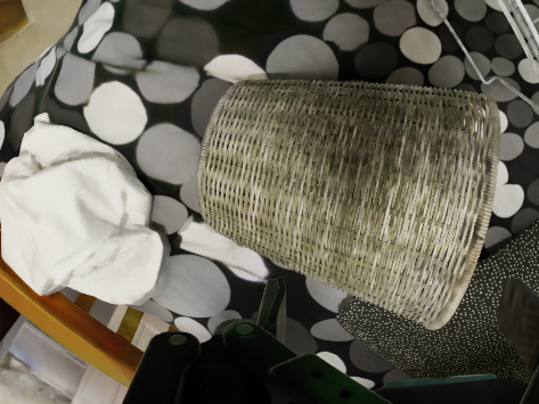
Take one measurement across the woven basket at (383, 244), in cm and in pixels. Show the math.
Physical size ≈ 21.2 cm
Opposite edges: (331, 285), (360, 82)
Apparent size = √((360 − 331)² + (285 − 82)²) = 205 px
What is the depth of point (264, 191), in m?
0.384
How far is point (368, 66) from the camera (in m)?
0.502
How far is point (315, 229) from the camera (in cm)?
37.2
